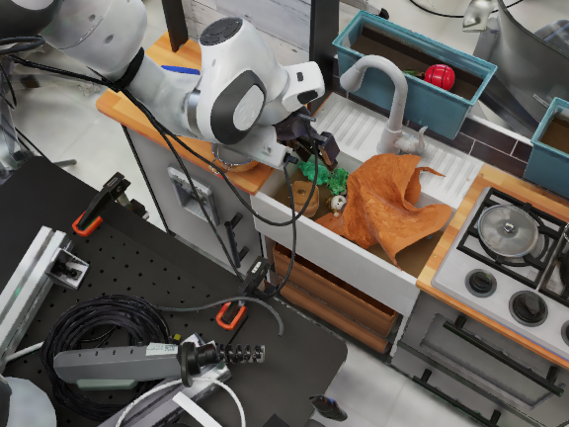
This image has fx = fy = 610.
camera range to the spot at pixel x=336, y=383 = 150 cm
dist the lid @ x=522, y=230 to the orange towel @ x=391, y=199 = 22 cm
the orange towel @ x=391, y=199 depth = 108 cm
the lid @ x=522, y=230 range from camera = 101 cm
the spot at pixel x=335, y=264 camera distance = 115 cm
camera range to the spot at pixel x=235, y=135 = 86 cm
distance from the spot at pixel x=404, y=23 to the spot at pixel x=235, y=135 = 145 cm
